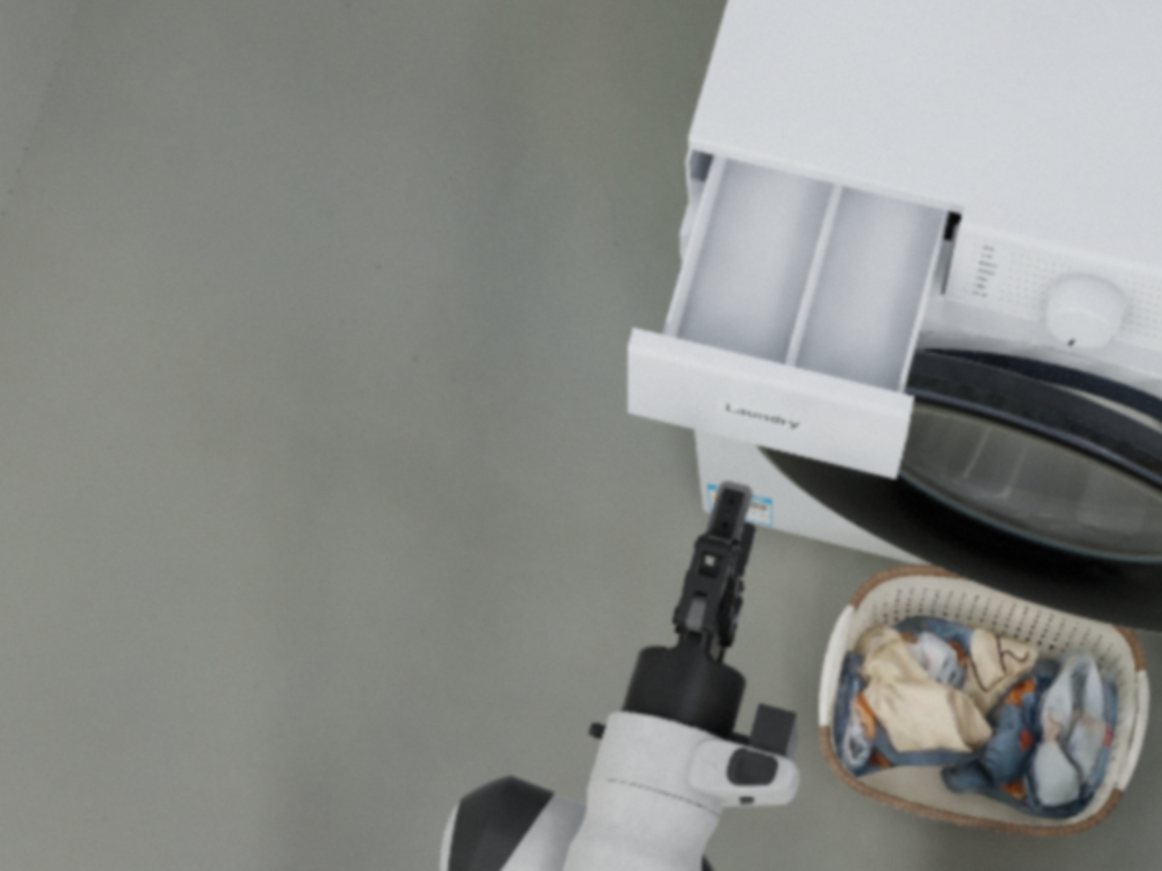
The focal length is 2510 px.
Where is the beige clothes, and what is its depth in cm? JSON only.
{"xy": [907, 667], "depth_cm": 241.6}
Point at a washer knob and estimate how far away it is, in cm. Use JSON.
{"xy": [1079, 316], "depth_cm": 173.8}
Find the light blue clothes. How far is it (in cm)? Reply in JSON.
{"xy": [1071, 737], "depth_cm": 242.4}
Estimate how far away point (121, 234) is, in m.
2.645
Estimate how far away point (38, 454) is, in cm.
258.2
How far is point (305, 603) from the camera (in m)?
2.539
